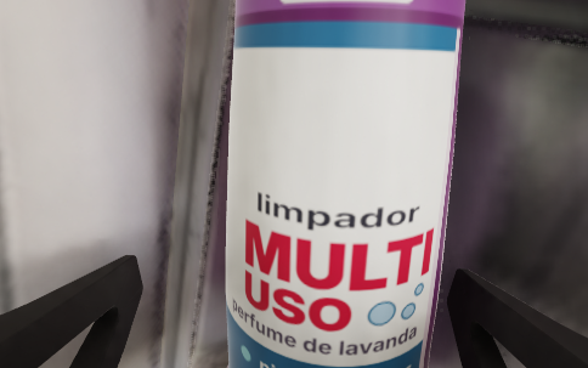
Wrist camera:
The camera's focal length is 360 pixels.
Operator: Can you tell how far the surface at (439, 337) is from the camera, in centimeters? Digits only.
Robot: 13.3
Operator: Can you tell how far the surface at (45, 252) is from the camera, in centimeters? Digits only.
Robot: 11.3
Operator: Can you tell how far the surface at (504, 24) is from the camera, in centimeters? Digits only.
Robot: 10.2
